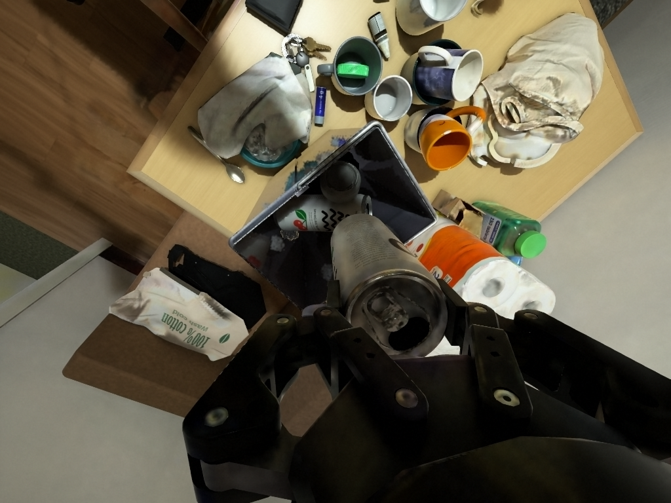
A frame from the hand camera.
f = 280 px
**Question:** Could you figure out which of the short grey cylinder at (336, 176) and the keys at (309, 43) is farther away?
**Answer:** the keys

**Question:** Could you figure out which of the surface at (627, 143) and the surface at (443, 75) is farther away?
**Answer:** the surface at (627, 143)

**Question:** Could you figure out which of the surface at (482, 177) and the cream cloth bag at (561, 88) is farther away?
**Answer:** the surface at (482, 177)

